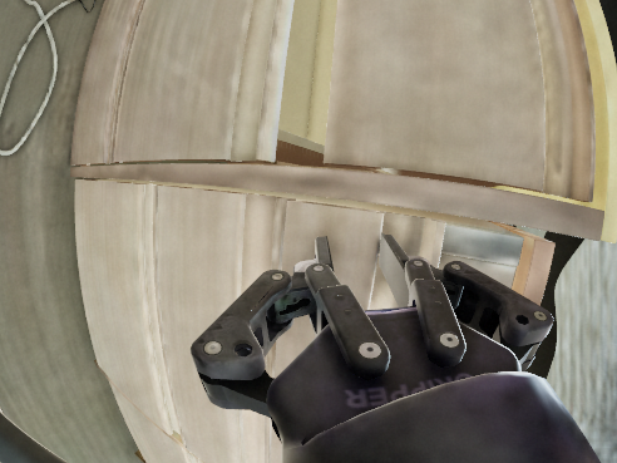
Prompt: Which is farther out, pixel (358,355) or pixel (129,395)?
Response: pixel (129,395)

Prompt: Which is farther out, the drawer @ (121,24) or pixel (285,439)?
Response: drawer @ (121,24)

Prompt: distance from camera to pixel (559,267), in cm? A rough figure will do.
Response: 34

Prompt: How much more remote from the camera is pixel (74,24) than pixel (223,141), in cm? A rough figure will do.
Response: 9

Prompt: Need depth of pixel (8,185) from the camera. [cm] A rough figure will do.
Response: 29

